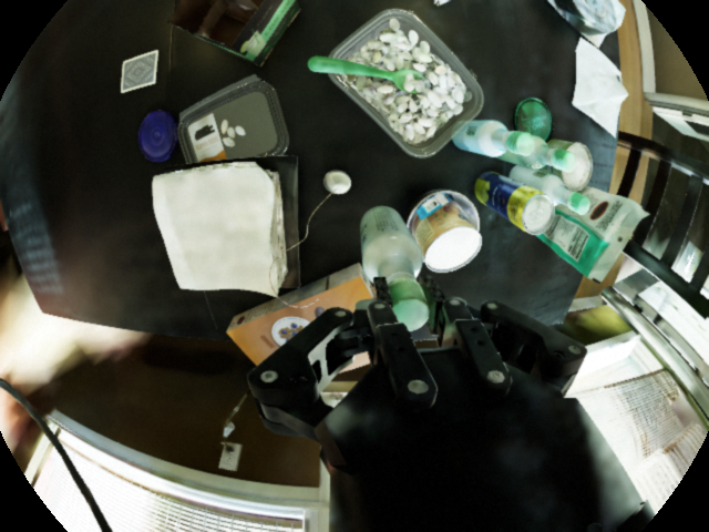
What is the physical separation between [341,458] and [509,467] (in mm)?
42

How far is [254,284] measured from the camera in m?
0.38

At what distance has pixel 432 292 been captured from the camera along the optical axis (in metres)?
0.14

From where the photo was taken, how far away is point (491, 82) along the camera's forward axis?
0.32 meters

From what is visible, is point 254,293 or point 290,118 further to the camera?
point 254,293

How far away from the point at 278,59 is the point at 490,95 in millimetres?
326

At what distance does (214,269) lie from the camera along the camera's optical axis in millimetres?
363

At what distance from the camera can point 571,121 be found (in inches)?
13.18

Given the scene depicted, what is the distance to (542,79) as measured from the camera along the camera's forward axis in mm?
303

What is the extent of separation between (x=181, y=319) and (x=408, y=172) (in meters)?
0.56

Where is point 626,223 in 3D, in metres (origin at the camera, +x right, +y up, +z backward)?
(0.375, 0.059, -0.232)

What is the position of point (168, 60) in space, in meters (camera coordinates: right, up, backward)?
(-0.301, 0.334, -0.271)

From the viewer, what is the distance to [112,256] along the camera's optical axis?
17.03 inches

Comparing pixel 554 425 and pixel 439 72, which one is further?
pixel 439 72

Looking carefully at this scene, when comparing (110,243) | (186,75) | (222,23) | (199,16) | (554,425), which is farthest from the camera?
(110,243)

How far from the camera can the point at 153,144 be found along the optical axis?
0.33m

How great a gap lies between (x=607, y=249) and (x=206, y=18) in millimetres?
588
